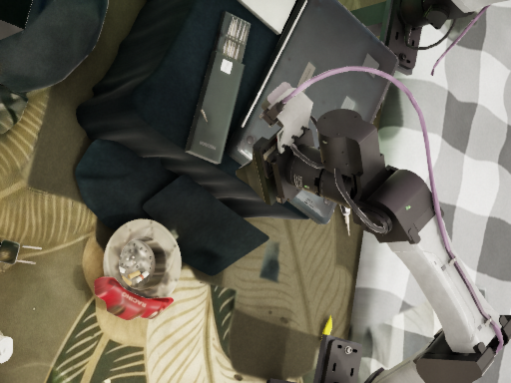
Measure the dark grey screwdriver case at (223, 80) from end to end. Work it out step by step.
True span: about 23.0 cm
Endpoints: (202, 158), (240, 18)
Span in the image = sqrt((240 - 202)^2 + (158 - 18)^2) = 145 px
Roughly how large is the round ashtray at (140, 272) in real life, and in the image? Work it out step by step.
True span: about 16.5 cm
Endpoints: (123, 320), (158, 222)
Span in the image = sqrt((158 - 123)^2 + (320 - 222)^2) = 104 px
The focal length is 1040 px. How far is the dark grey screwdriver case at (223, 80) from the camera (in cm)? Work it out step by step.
Depth = focal length * true span / span in the image = 1040 * 23.0 / 145 = 165.0 cm
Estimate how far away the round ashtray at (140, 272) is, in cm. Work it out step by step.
Depth = focal length * true span / span in the image = 1040 * 16.5 / 104 = 165.0 cm
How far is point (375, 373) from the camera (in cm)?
160.6
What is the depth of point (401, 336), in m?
1.940
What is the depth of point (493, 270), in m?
2.105
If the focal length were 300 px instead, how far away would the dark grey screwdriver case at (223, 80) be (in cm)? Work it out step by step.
Depth = focal length * true span / span in the image = 300 * 23.0 / 145 = 47.6 cm
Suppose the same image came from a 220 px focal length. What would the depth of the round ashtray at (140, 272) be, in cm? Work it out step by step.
Depth = focal length * true span / span in the image = 220 * 16.5 / 104 = 34.9 cm
